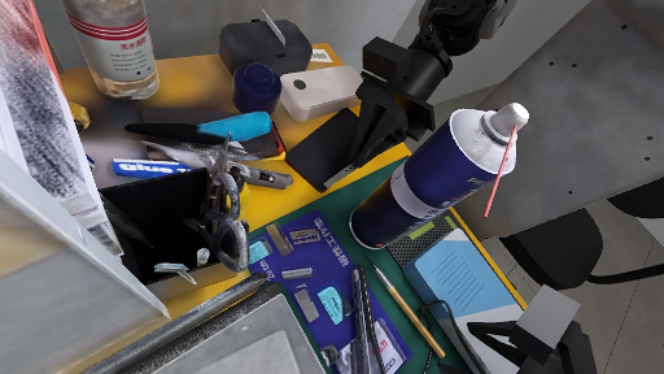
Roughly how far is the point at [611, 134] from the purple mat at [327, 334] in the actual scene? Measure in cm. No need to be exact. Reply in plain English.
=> Just about 37 centimeters.
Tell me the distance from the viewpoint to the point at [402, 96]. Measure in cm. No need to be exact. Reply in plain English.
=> 33 centimeters.
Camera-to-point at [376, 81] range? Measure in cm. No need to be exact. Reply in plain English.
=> About 35 centimeters.
